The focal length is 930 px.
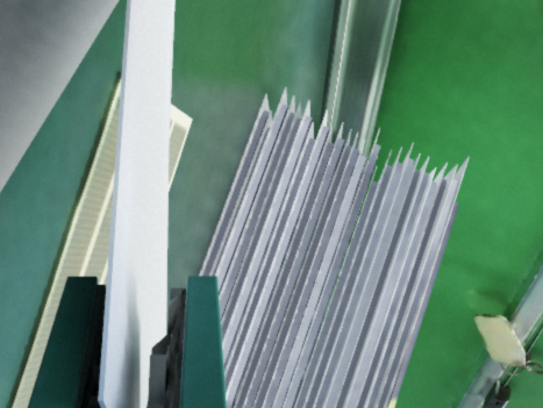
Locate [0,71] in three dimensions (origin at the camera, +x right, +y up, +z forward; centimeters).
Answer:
(-6.0, 2.9, 20.1)

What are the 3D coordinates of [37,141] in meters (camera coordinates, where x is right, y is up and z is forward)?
(-0.061, 0.016, 0.241)

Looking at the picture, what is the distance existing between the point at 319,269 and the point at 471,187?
38.9 cm

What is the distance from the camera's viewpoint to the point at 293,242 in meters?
0.51

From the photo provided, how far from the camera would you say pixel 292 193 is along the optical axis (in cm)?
51.4

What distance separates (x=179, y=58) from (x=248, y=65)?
0.12 metres

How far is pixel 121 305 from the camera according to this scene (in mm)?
115

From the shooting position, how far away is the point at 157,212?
18.2 centimetres

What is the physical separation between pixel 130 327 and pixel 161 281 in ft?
0.21

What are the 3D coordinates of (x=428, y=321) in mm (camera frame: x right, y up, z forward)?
(182, -136, 1109)

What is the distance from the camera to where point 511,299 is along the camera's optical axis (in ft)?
3.28

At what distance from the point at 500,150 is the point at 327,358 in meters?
0.37

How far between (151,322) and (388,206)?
0.35m

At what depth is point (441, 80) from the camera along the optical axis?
2.489ft

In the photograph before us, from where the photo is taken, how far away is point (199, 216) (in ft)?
1.51

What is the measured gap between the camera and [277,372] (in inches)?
19.24

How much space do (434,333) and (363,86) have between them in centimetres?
43.4

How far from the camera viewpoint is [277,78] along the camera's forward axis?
55.0 cm
